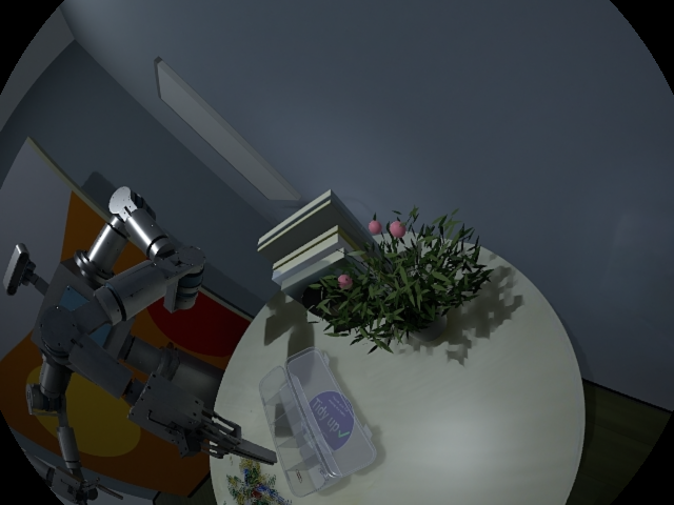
hey which is further back, the book located at (x=290, y=257) or point (x=197, y=394)
Tell me briefly.
It would be point (x=197, y=394).

hey which is further back, the clear organizer box located at (x=309, y=398) or point (x=422, y=281)
Tell me briefly.
It would be the clear organizer box located at (x=309, y=398).

hey which is further back, point (x=328, y=205) or point (x=161, y=239)
Tell me briefly.
It would be point (x=161, y=239).

hey which is further back, point (x=299, y=234) or point (x=112, y=340)
Tell me briefly.
It would be point (x=112, y=340).

Point (x=75, y=289) — depth (inches)? Tell me briefly.
I'd say 16.4 inches.

In the actual world, point (x=422, y=281) is how far from the clear organizer box located at (x=309, y=398) (inches)? Tell me briefly.
About 13.0 inches.

What distance is there between the book located at (x=290, y=257) and point (x=161, y=239) (inches)? Tell me briefly.
That's roughly 12.5 inches.

